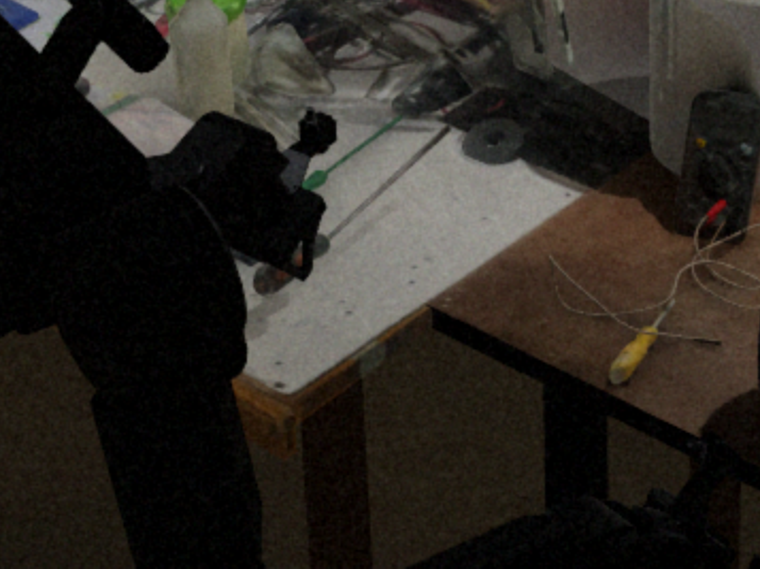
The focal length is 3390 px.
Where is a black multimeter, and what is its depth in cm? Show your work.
Location: (718, 186)
Edges: (681, 159), (757, 172)
Size in pixels = sqrt((757 - 681)^2 + (172 - 159)^2) = 77 px
True size: about 7.2 cm
Distance from the camera = focal length * true size / size in pixels = 3390 * 7.2 / 77 = 317.0 cm
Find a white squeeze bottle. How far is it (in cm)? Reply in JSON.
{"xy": [199, 69], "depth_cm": 335.9}
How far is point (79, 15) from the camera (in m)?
2.496
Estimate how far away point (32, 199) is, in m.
2.372
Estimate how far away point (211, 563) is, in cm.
242.2
